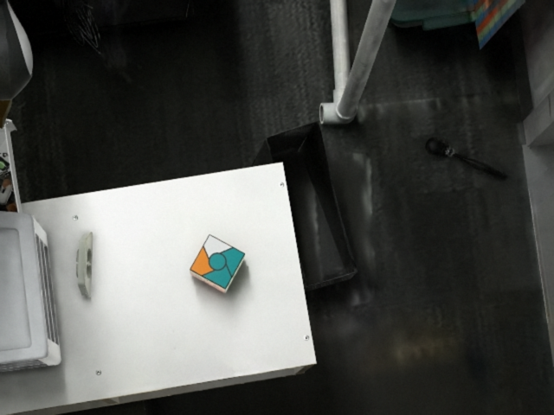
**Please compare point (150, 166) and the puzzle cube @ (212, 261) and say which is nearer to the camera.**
The puzzle cube @ (212, 261).

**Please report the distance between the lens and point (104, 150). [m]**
3.15 m.

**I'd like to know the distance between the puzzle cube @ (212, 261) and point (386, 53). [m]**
1.04 m.

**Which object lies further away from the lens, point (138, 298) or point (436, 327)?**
Point (436, 327).

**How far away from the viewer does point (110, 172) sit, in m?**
3.15 m.

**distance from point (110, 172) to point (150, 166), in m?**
0.08 m.

